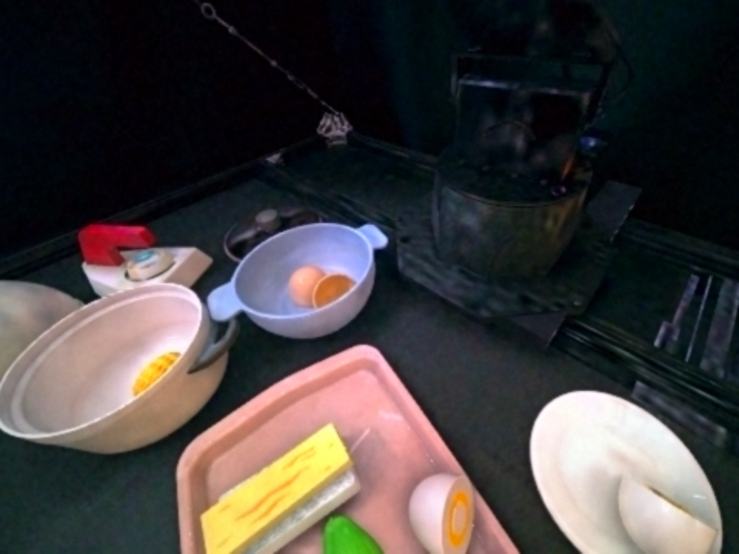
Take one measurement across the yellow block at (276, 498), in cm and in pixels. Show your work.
Real size ≈ 2.7 cm
Edge pixels: (259, 474), (288, 515)
Size in pixels = √((288 − 259)² + (515 − 474)²) = 50 px
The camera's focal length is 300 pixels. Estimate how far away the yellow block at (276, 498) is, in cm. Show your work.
Distance = focal length × real size / size in pixels = 300 × 2.7 / 50 = 16.2 cm
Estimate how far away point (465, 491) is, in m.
0.17
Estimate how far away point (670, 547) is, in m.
0.14
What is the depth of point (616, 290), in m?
0.29
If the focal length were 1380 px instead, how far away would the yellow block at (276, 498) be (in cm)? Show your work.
Distance = focal length × real size / size in pixels = 1380 × 2.7 / 50 = 74.5 cm
